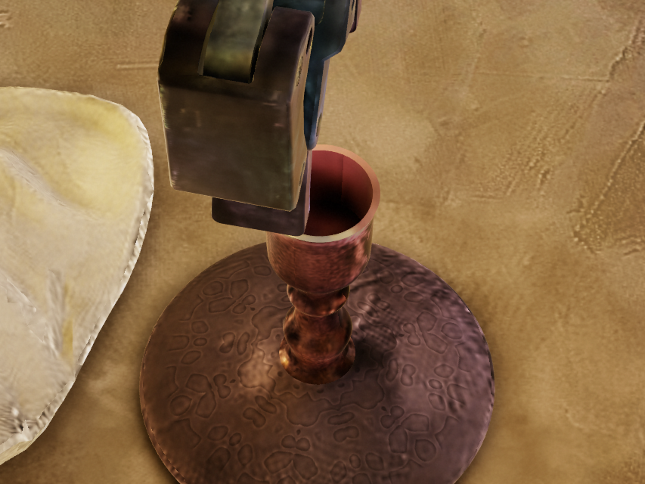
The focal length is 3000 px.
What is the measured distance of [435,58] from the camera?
87.0cm

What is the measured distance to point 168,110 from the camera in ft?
1.940

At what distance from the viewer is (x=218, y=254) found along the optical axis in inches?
32.69

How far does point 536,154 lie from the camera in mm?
850

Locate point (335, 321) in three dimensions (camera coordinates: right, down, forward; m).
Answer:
(0.003, 0.020, 0.772)

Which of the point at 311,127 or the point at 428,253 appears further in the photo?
the point at 428,253

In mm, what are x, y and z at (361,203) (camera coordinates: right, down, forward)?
(10, -10, 747)

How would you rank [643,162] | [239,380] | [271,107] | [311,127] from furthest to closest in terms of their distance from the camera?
[643,162]
[239,380]
[311,127]
[271,107]

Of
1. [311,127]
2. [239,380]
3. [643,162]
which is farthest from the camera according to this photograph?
[643,162]

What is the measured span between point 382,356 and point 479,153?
0.085 metres

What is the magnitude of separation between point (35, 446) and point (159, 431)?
0.110ft

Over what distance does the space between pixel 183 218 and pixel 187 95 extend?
25.4 centimetres

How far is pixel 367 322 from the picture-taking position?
79.9 centimetres

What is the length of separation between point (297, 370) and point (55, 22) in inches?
5.95

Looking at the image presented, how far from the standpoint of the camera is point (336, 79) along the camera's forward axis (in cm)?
86.6

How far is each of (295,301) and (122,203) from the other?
7.9 cm

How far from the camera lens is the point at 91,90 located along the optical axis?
863 mm

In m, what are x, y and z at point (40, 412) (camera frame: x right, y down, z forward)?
(-0.073, 0.044, 0.771)

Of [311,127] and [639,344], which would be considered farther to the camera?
[639,344]

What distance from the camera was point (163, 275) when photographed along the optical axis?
826 millimetres

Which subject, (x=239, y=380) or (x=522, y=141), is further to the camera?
(x=522, y=141)

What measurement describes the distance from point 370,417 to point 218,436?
0.040 m

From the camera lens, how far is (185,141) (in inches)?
23.74
